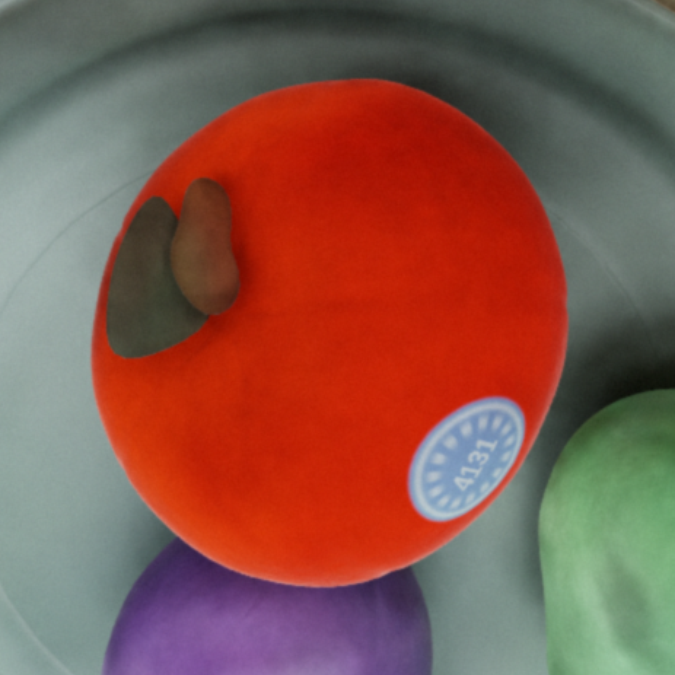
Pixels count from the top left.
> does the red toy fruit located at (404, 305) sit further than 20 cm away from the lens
No
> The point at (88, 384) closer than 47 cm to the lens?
Yes
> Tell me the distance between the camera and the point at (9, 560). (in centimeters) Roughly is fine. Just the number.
22
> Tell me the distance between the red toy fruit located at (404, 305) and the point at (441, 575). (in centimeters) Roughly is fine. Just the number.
12
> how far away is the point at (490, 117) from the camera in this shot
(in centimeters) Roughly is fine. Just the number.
18
